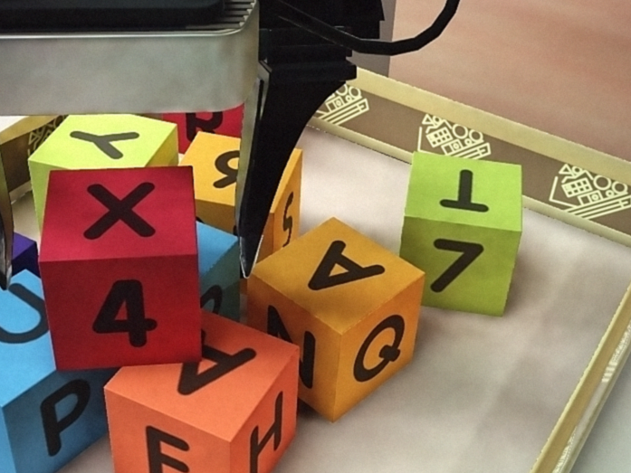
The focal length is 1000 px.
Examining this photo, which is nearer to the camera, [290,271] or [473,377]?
[290,271]

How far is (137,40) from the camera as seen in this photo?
232mm

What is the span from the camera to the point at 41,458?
362mm

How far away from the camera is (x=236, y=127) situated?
514mm

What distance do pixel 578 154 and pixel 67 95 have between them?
305mm

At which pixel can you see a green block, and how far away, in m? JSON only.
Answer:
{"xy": [459, 269], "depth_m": 0.437}

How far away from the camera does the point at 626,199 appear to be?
1.582 ft

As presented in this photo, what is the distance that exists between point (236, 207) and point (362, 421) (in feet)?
0.352

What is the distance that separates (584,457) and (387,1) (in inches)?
44.28

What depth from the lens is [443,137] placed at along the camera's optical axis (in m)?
0.521

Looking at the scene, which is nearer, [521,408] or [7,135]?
[521,408]

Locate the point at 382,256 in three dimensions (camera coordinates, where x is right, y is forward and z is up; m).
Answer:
(0.027, 0.402, -0.008)

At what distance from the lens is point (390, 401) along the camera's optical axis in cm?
40.9

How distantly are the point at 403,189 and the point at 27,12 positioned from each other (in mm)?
317

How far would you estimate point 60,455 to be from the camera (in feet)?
1.214

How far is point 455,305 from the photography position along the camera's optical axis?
0.450 metres

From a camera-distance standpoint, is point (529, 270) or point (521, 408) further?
point (529, 270)

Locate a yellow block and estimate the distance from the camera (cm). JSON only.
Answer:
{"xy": [310, 284], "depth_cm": 38.6}

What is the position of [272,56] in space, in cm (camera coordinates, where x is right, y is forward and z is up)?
(-1.4, 32.1, 5.8)

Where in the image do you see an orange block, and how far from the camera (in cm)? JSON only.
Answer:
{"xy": [215, 465], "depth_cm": 33.7}

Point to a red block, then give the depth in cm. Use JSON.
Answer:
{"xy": [93, 305], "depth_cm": 32.9}
